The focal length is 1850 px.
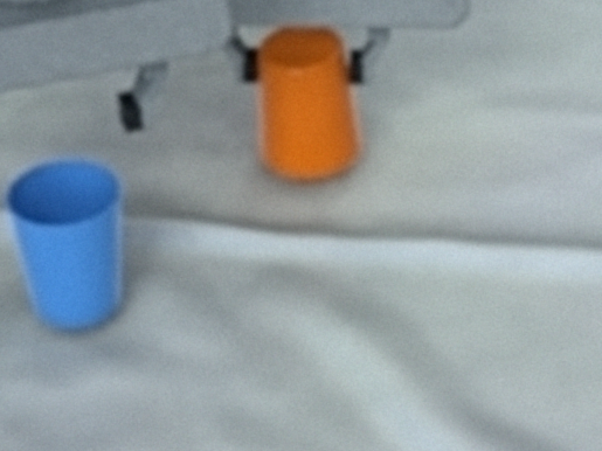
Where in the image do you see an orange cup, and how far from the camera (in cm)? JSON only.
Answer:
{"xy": [315, 146], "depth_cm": 114.3}

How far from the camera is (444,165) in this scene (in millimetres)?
1184

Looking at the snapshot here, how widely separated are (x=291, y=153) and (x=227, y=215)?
55 millimetres

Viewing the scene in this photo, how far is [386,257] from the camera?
110.6 cm

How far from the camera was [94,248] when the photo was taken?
1016mm

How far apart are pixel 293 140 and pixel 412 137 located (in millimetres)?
103

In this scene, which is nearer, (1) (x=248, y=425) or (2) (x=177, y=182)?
(1) (x=248, y=425)

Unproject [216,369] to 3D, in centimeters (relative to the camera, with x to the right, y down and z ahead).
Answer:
(-4.7, 8.0, 103.0)

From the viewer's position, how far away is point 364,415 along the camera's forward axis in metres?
1.001

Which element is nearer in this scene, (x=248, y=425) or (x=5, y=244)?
(x=248, y=425)

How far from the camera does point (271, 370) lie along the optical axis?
3.374 ft

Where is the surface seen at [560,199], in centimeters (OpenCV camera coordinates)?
(16.2, -1.6, 115.2)

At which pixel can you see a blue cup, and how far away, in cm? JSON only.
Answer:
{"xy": [74, 242], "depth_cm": 100.7}

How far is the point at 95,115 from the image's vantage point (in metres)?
1.236

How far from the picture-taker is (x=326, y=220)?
3.737 feet

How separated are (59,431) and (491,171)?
342 mm

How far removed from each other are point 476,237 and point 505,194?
2.06 inches

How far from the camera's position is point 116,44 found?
37.55 inches
